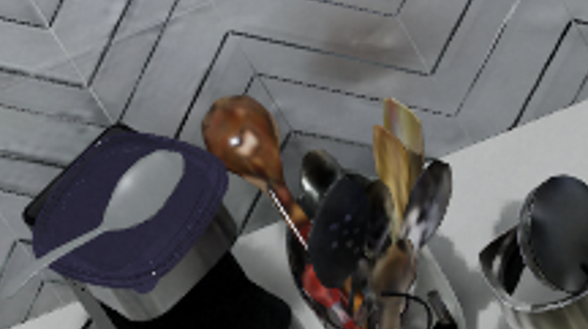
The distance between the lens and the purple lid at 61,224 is four hundred seventy-two centimetres.
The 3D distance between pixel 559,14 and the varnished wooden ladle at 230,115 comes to thirty-four centimetres.
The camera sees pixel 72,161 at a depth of four hundred seventy-nine centimetres.
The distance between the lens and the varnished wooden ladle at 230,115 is four hundred seventy-seven centimetres.
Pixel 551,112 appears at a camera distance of four hundred ninety-four centimetres.
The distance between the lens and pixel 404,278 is four hundred forty-eight centimetres.
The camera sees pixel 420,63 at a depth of four hundred eighty-seven centimetres.
